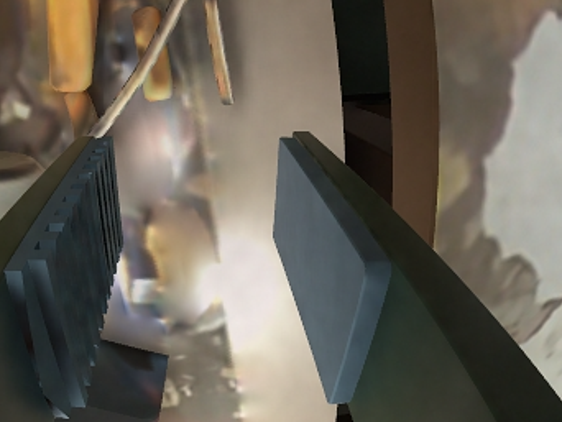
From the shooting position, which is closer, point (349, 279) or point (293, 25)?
point (349, 279)

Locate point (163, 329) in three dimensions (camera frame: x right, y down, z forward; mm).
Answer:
(-49, 51, 170)

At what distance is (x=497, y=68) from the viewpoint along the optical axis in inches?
3.28

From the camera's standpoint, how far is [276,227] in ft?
0.28

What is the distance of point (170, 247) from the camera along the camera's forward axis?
0.516 ft

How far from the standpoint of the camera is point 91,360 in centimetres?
5.4

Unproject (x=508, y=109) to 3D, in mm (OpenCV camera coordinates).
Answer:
(53, -23, 87)

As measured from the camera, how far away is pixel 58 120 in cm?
13.5

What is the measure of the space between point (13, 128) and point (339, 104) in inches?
4.76

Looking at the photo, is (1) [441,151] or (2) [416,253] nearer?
(2) [416,253]

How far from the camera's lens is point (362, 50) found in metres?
0.57

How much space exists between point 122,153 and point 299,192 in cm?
9.7

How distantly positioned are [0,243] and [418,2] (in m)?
0.10

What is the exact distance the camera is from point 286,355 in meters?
0.18

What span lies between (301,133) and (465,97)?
38 mm

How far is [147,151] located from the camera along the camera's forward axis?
14.4cm

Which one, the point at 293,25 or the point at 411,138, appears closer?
the point at 411,138
